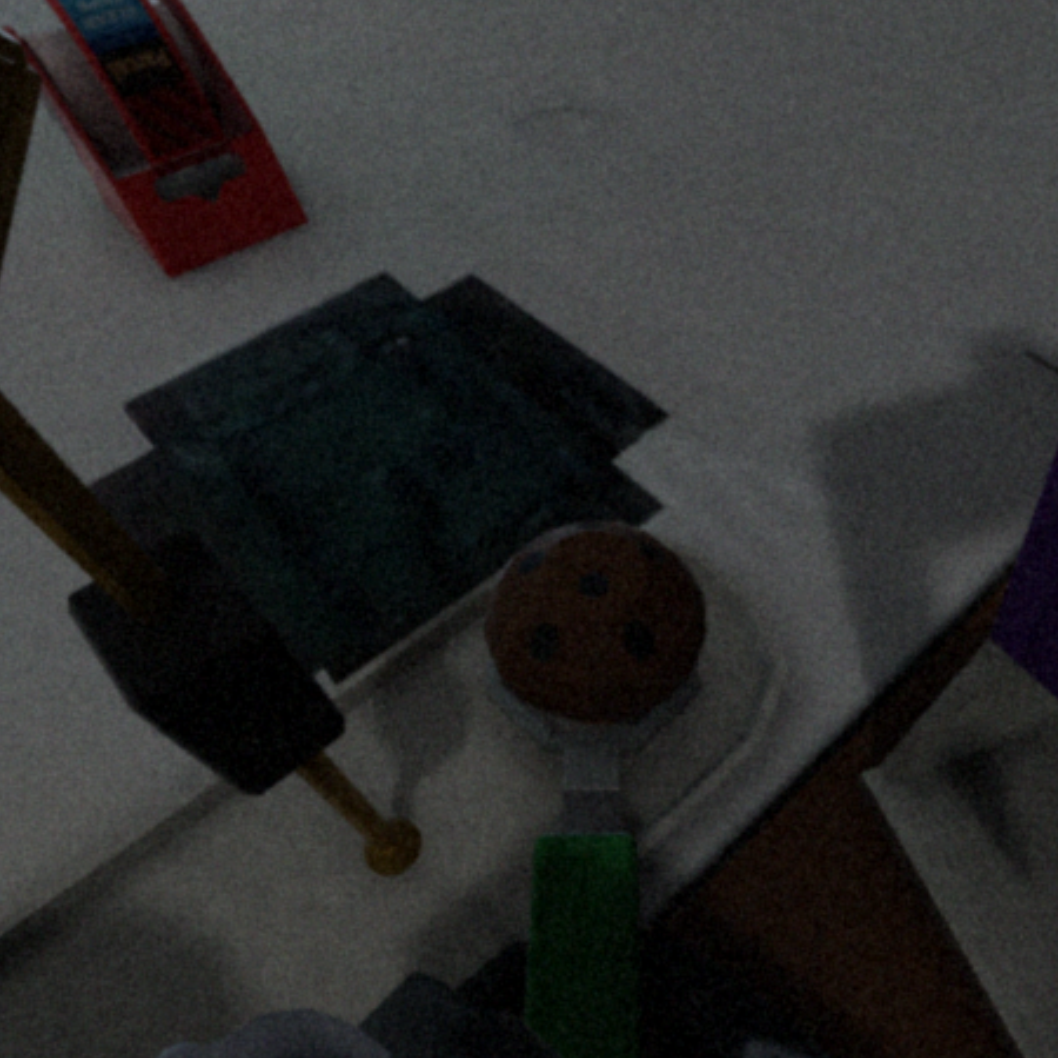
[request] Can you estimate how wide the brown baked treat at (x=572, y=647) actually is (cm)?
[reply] I'd estimate 4.4 centimetres.
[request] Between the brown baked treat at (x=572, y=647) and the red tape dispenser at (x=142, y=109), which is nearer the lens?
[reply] Closer: the brown baked treat
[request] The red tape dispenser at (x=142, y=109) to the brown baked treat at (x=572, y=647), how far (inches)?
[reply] About 10.3 inches apart.
